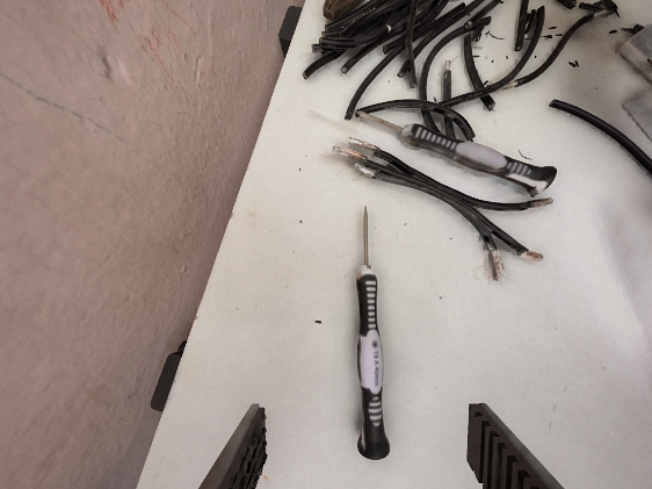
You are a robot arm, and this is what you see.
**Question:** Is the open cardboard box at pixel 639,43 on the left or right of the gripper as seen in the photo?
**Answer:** right

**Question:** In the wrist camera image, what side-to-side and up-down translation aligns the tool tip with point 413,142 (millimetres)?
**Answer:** right: 39 mm / up: 143 mm

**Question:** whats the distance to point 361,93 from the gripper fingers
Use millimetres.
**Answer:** 205 mm

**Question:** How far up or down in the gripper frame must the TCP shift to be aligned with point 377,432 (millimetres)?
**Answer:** down: 28 mm

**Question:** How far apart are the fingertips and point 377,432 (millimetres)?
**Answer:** 41 mm

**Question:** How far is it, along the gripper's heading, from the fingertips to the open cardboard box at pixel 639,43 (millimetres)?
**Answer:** 96 mm

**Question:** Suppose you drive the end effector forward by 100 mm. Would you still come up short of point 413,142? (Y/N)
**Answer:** N

